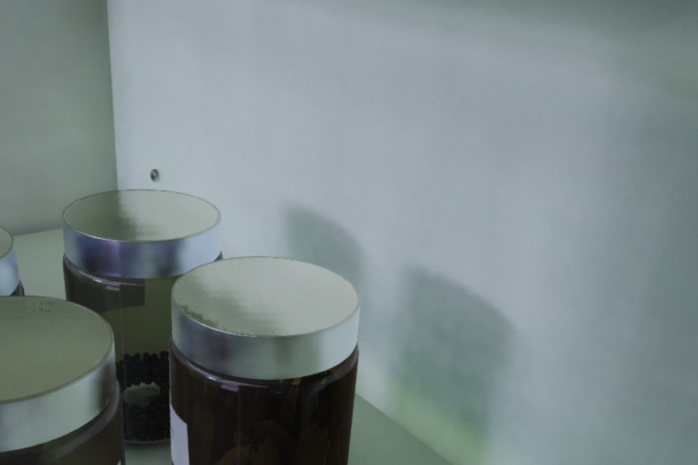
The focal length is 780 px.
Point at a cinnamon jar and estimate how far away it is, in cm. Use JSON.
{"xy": [242, 461], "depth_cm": 31.4}
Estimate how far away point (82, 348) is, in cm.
27.2
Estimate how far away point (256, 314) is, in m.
0.304
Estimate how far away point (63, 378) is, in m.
0.254
